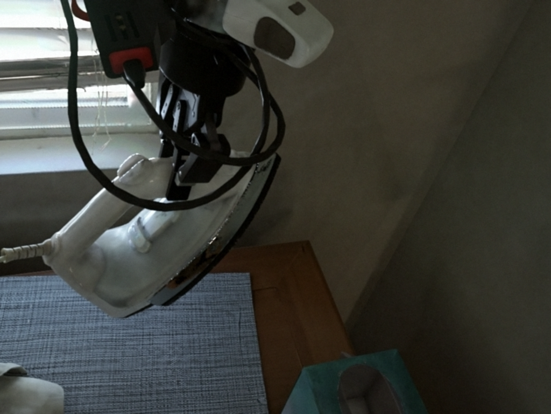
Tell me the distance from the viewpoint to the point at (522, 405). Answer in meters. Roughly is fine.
Its depth is about 0.76m.
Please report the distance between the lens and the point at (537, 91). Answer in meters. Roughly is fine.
I'd estimate 0.69m.
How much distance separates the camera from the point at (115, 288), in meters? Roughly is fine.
That's 0.52m.
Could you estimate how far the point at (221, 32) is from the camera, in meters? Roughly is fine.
Estimated at 0.35m.
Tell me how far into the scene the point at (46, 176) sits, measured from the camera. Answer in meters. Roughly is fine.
About 0.68m.
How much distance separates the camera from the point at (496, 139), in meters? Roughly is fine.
Roughly 0.77m from the viewpoint.
